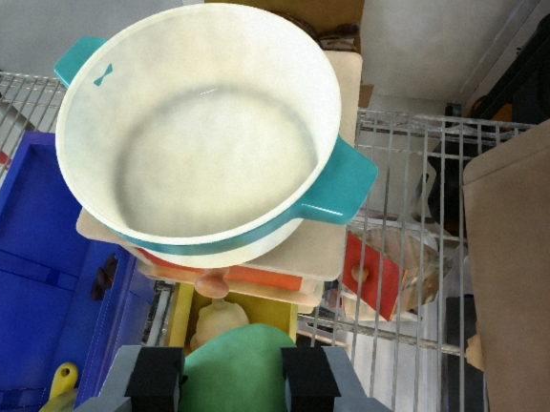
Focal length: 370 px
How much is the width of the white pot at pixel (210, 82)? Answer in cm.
12.4
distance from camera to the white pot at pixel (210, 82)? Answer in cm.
23.2
